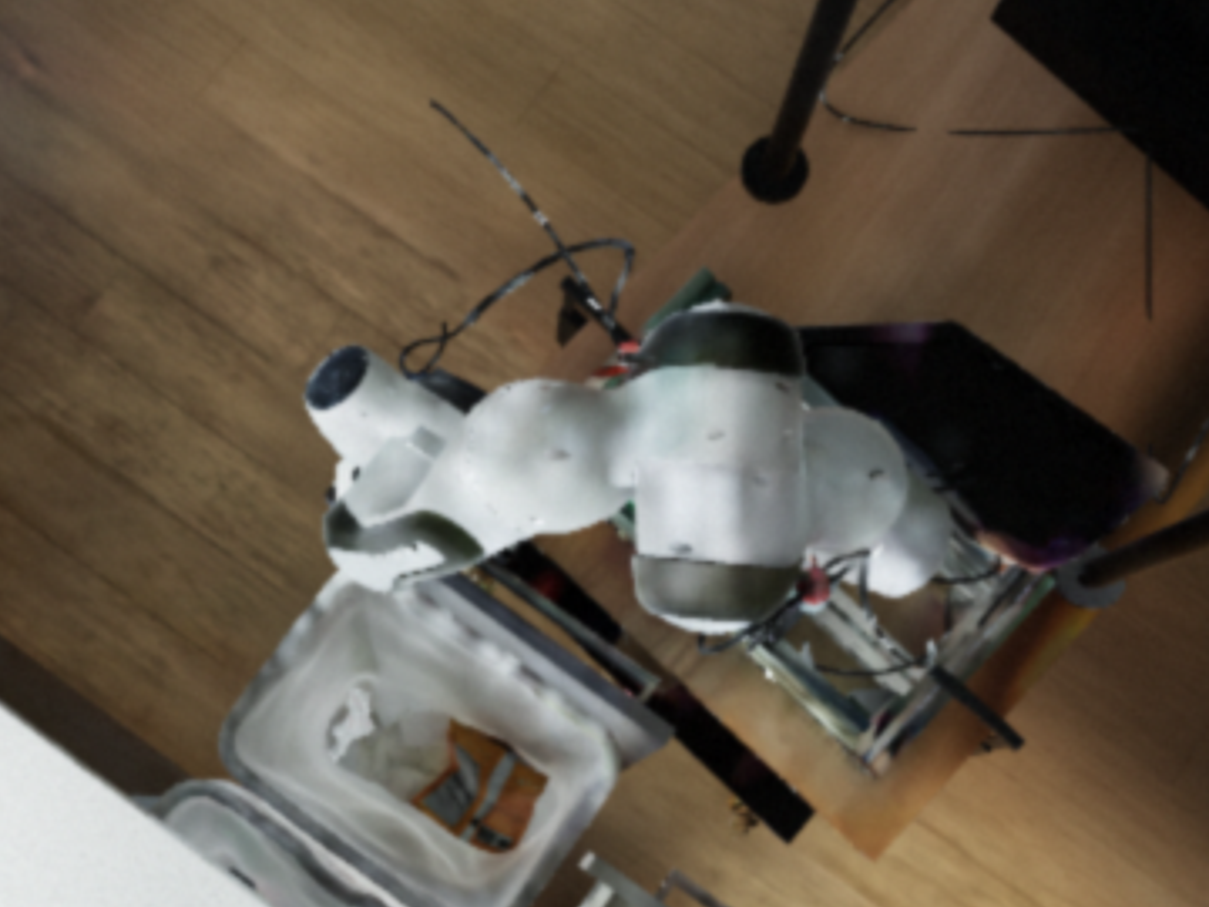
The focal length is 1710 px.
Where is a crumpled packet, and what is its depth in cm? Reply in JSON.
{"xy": [502, 794], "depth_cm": 206.5}
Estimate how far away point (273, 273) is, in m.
2.640
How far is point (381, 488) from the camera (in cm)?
141.9
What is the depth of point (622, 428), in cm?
113.2
